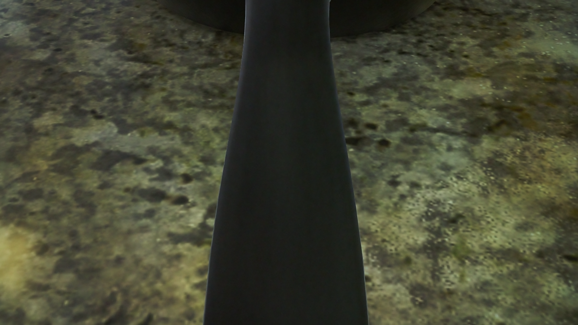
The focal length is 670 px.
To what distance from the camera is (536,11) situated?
0.880 feet

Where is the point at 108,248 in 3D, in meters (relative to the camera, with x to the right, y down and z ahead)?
(-0.044, 0.021, 0.164)

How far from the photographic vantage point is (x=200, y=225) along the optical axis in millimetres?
171

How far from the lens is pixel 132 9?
0.861 ft

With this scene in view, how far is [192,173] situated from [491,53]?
0.399 feet

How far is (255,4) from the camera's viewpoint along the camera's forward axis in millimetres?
146

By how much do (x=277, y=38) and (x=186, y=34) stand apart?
0.390 ft

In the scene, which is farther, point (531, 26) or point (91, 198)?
point (531, 26)

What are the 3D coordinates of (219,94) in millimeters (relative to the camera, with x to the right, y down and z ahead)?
(-22, -22, 217)

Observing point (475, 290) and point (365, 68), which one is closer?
point (475, 290)

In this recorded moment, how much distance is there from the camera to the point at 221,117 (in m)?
0.207

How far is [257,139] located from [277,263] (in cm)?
2.6

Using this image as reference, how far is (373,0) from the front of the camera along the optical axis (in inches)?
8.98

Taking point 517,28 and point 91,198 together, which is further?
point 517,28

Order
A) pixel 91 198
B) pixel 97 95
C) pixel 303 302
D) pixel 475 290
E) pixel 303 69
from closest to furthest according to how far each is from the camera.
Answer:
pixel 303 302 < pixel 303 69 < pixel 475 290 < pixel 91 198 < pixel 97 95

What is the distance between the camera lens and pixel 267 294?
0.318ft

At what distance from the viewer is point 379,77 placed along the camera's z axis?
0.227 m

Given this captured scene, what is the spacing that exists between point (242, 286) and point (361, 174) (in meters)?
0.095

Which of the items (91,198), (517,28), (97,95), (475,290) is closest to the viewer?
(475,290)

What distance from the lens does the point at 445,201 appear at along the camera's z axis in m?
0.179

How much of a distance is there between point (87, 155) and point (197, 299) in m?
0.063

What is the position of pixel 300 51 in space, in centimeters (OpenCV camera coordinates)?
(0.2, -2.2, 13.3)

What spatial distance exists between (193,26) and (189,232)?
0.109 meters
